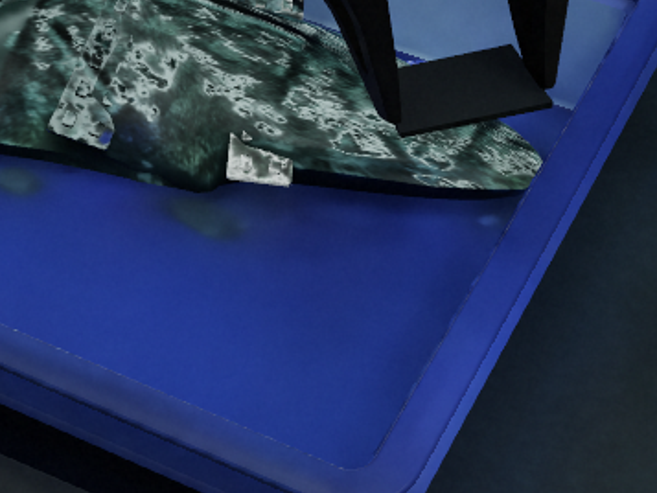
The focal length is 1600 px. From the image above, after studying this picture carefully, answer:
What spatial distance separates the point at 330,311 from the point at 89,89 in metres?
0.121

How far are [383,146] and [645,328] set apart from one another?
10.7 centimetres

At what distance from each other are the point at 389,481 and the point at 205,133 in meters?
0.185

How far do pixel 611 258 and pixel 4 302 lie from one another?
0.202m

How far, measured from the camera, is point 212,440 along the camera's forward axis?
1.355ft

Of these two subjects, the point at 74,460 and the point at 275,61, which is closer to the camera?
the point at 74,460

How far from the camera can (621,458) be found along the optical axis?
1.589 feet

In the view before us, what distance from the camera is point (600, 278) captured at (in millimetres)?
530

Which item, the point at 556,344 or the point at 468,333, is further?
the point at 556,344

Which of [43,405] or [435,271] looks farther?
[435,271]

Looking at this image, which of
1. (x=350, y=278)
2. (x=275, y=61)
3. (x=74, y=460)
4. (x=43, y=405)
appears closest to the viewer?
(x=43, y=405)

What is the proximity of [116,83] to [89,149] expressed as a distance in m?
0.026

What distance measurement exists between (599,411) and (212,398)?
120 millimetres

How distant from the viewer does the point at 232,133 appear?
0.548 meters

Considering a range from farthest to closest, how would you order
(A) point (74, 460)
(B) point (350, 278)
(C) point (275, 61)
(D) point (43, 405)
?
(C) point (275, 61) > (B) point (350, 278) > (A) point (74, 460) > (D) point (43, 405)

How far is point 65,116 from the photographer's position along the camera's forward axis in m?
0.552

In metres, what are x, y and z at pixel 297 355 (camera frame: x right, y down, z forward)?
(-0.010, 0.035, 0.507)

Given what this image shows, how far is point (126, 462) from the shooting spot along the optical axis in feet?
1.595

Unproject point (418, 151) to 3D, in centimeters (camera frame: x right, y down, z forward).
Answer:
(3.1, -3.2, 54.4)

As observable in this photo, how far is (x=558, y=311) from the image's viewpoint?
1.711ft

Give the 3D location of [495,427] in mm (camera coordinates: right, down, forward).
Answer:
(52, 56, 492)

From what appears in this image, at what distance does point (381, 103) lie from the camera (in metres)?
0.437

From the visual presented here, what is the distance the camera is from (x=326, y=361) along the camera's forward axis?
0.506m
